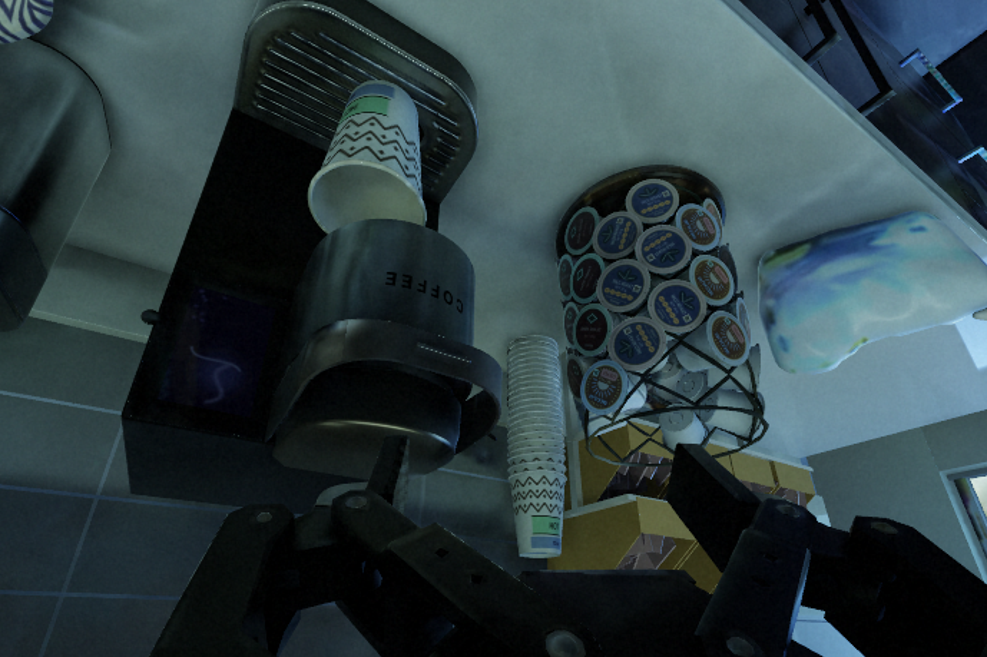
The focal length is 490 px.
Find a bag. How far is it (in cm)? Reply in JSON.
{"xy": [913, 285], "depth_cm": 53.9}
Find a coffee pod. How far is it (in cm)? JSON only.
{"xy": [656, 256], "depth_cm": 45.8}
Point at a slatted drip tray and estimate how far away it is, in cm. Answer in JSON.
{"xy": [295, 57], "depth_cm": 38.2}
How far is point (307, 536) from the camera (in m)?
0.106
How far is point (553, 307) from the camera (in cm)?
74.1
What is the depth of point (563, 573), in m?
0.096
